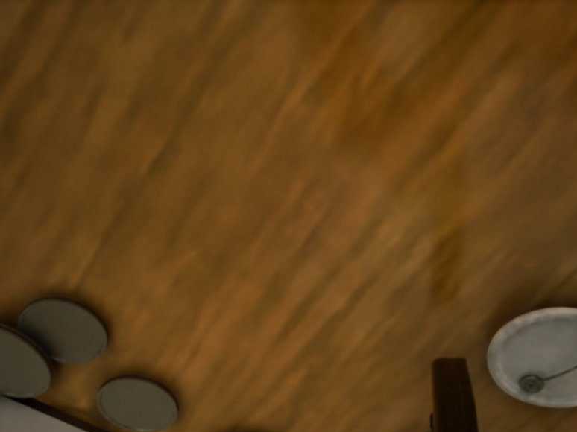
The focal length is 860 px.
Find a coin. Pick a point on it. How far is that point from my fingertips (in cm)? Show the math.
Where the fingertips would meet: at (555, 408), depth ~ 16.5 cm
Coin: at (153, 400), depth ~ 19.1 cm
Forward = object depth - fingertip depth = 19.1 - 16.5 = 2.6 cm
Right of the fingertips ~ -8.5 cm
Down from the fingertips ~ 0.3 cm
Total distance = sqrt(forward**2 + right**2 + down**2) = sqrt(2.6**2 + (-8.5)**2 + 0.3**2) = 8.9 cm
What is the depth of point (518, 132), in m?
0.147
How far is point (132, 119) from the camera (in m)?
0.150
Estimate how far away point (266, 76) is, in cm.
14.3
